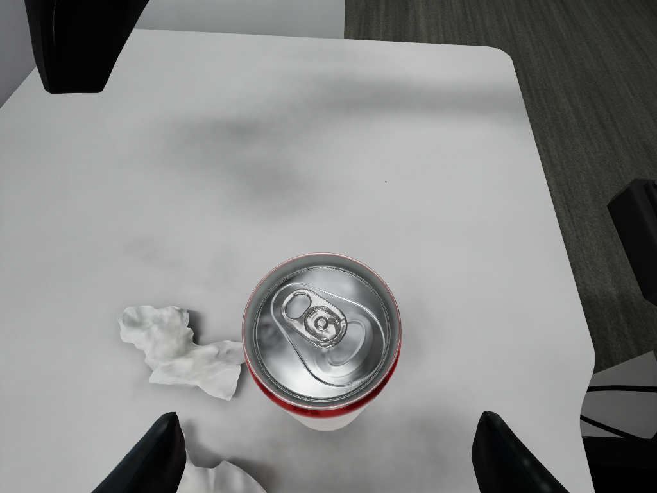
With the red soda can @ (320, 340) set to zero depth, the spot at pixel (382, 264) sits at 17.6 cm.
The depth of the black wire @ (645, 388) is 35.5 cm.
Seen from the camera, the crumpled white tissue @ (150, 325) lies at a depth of 22.9 cm.
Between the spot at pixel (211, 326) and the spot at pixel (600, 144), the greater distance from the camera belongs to the spot at pixel (600, 144).
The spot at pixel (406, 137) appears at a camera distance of 36.5 cm.
